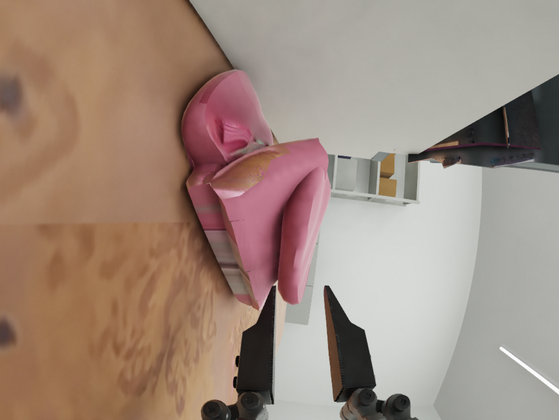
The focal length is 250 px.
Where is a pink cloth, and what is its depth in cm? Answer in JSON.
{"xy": [254, 223], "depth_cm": 11.8}
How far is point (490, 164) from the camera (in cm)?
22.8
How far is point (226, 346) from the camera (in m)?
0.211
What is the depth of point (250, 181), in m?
0.106
